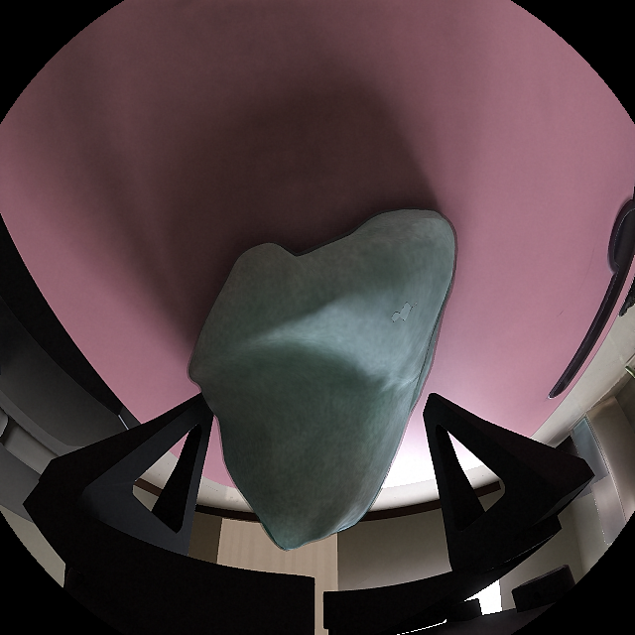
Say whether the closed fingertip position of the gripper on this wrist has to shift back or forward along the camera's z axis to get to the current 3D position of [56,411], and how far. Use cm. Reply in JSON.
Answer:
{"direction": "forward", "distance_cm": 11.6}

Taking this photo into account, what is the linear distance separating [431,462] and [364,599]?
0.20m

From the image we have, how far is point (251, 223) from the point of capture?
72mm

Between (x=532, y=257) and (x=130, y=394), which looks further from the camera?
(x=130, y=394)

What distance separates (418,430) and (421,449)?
44 mm

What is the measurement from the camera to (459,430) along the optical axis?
7.6 centimetres

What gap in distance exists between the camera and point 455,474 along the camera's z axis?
0.262 ft

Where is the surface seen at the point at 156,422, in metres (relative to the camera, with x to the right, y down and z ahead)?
(-0.054, 0.035, 0.069)

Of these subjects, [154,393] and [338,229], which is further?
[154,393]

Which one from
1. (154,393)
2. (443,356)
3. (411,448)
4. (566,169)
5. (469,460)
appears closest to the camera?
(566,169)

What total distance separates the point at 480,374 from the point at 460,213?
9.3cm

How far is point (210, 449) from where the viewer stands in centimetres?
18.3

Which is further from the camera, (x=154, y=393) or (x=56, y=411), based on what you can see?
(x=56, y=411)

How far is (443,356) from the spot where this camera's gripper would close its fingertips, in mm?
62

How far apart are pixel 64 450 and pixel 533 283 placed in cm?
165.7

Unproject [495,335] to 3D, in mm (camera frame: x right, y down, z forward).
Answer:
(85, 9, 101)

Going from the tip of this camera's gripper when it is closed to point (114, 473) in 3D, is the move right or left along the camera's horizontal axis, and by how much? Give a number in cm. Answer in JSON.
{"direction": "left", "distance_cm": 5.2}

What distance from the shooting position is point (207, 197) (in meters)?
0.07

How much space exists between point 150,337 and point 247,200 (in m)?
0.08

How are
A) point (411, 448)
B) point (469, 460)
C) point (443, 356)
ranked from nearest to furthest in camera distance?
point (443, 356) → point (411, 448) → point (469, 460)

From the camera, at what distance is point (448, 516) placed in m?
0.07

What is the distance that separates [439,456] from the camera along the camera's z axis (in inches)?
3.46

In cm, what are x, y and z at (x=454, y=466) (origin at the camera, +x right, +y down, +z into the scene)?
(5.6, 6.1, 8.2)

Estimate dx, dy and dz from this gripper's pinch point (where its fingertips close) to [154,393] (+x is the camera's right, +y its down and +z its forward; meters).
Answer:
(-0.102, 0.008, 0.025)

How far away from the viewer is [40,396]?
0.665 feet

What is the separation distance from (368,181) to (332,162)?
11 millimetres

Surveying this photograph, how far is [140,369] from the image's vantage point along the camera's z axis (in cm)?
11.8
